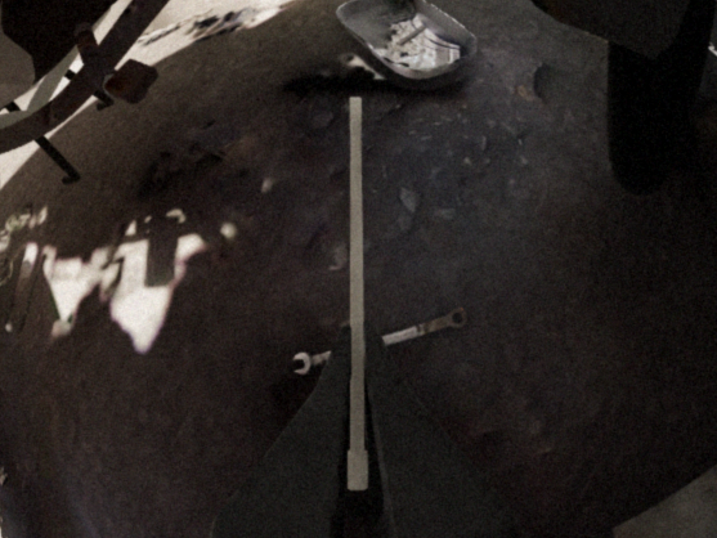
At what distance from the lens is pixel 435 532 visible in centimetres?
4.0

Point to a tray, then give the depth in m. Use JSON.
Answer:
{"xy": [386, 17], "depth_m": 0.443}

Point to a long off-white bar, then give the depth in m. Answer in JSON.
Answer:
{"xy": [355, 402], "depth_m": 0.099}

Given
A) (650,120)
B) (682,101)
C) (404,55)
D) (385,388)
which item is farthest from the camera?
(404,55)

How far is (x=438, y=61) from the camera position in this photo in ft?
1.30

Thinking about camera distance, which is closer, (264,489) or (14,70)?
(264,489)

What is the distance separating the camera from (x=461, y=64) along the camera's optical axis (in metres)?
0.39

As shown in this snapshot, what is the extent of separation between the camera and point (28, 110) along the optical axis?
0.21 metres

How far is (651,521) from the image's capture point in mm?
144

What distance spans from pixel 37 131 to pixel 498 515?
355mm

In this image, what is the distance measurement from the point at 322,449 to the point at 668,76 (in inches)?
8.00

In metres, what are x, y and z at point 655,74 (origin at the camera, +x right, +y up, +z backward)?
(0.142, 0.093, -0.105)

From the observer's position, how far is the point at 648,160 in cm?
16.0

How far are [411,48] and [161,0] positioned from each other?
1.154ft

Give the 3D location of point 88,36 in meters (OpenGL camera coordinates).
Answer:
(-0.189, 0.165, -0.155)

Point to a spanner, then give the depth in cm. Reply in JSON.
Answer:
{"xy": [433, 324], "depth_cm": 29.0}

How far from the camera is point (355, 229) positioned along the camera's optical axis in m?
0.12

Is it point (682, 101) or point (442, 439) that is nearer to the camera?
point (442, 439)

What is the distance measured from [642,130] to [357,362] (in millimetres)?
197

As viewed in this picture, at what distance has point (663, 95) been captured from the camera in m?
0.11
